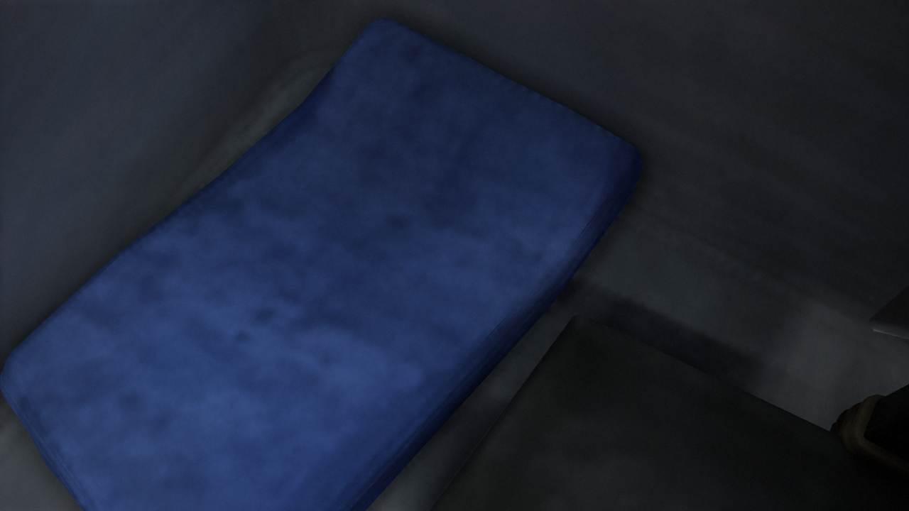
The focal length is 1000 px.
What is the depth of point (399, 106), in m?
0.19
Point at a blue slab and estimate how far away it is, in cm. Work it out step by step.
Position in the image: (357, 306)
Edge pixels: (217, 176), (445, 422)
Size in pixels = √((445 − 217)² + (422 − 176)²) = 335 px
Actual size ≈ 5.9 cm
Depth = focal length × actual size ÷ size in pixels = 1000 × 5.9 ÷ 335 = 17.6 cm
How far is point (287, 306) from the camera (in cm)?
16.4
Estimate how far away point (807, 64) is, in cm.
16.6
